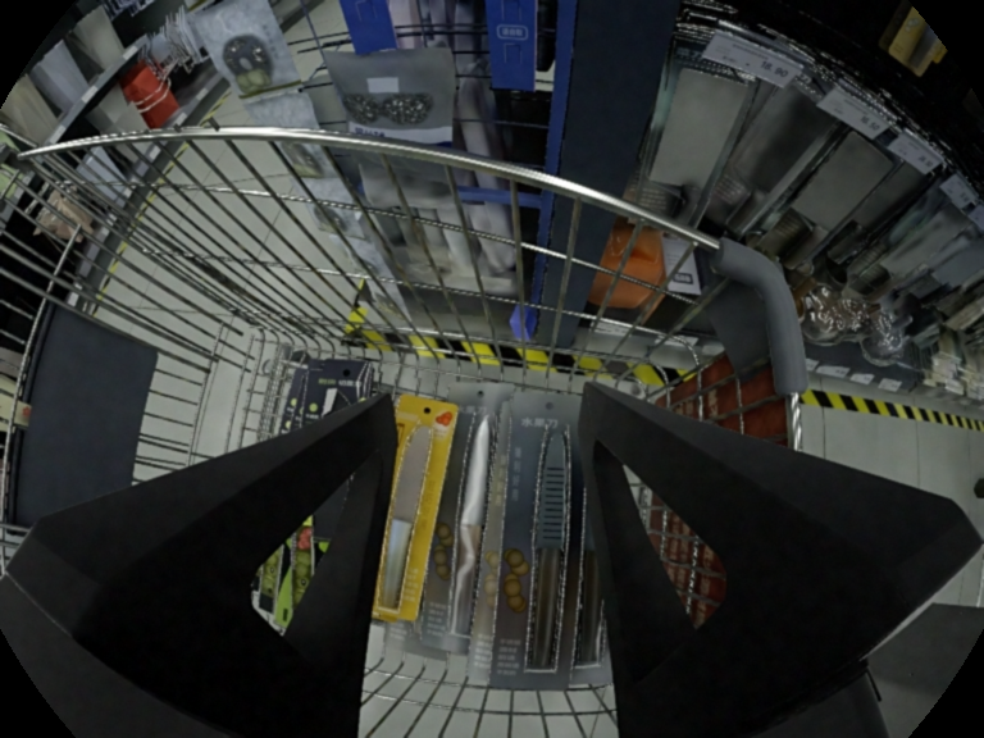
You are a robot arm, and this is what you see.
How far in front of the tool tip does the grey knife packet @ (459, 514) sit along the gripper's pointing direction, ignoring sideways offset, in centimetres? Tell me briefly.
Roughly 17.2cm ahead of the tips.
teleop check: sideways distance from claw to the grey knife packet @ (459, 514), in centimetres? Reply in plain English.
3.1cm to the left to line up with the grey knife packet @ (459, 514).
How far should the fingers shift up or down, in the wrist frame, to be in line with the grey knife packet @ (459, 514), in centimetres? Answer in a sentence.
I'd say 24.8cm down.
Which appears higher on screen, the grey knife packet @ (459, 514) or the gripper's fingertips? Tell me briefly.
In the frame, the gripper's fingertips appear higher than the grey knife packet @ (459, 514).
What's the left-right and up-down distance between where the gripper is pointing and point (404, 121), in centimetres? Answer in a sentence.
Move 9.2cm to the left and 11.8cm up.
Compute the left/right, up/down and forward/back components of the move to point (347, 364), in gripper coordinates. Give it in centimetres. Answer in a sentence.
Using the gripper's own axes, the move from the fingertips to point (347, 364) is 16.7cm to the left, 14.9cm down and 30.2cm forward.
